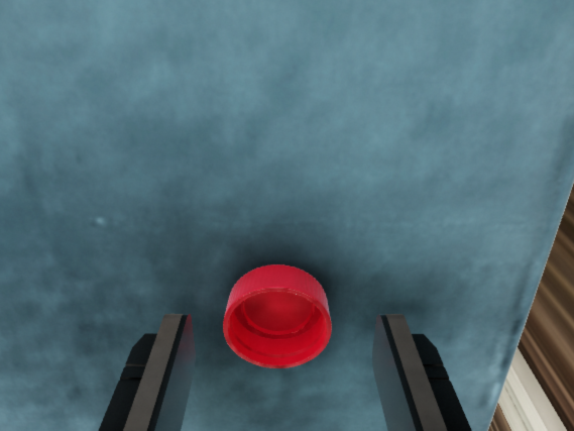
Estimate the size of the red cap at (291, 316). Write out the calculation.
True size ≈ 3.1 cm
Edge pixels: (223, 316), (329, 316)
Size in the image = 329 − 223 = 106 px
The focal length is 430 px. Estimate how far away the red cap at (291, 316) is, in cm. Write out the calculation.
Depth = focal length × true size / size in the image = 430 × 3.1 / 106 = 12.6 cm
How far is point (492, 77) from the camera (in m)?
0.110
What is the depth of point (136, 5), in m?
0.104
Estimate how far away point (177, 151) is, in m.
0.120
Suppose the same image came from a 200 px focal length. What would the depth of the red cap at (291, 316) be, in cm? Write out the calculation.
Depth = focal length × true size / size in the image = 200 × 3.1 / 106 = 5.8 cm
